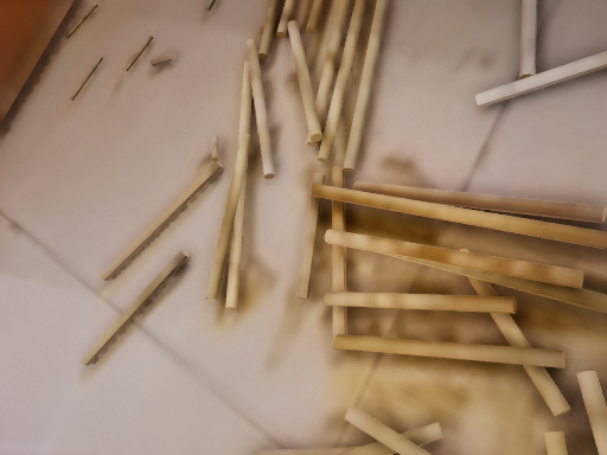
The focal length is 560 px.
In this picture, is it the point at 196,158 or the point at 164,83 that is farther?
the point at 164,83

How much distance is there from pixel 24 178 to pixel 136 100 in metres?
0.139

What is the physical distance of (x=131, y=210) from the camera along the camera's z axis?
15.54 inches

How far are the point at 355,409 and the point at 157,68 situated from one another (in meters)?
0.310

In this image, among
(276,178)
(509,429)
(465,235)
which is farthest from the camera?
(276,178)

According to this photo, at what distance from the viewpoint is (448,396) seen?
23.7 cm

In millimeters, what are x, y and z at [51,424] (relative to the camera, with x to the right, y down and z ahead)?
(-164, 129, 368)

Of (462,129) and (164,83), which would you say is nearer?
(462,129)

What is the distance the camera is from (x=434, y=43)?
0.299 meters

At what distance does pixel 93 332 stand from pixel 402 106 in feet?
0.809

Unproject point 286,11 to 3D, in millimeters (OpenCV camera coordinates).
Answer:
(-11, -139, 362)

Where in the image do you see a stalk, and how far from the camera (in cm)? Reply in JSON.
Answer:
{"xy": [455, 215], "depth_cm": 25.0}

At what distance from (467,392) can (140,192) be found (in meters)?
0.261

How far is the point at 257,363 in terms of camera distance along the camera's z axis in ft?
0.968

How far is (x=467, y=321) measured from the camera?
9.55 inches

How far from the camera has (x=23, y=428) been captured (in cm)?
38.3

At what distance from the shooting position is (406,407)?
0.245 metres

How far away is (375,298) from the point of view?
0.256 m
